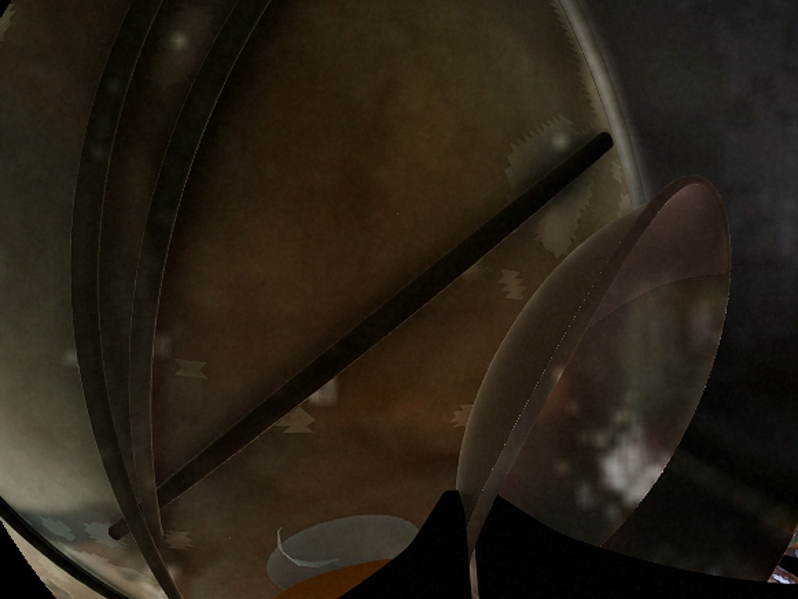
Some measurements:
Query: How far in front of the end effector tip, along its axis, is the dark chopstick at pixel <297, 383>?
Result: 1.4 centimeters
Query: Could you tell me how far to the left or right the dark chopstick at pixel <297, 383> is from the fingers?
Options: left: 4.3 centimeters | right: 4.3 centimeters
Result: left: 4.3 centimeters
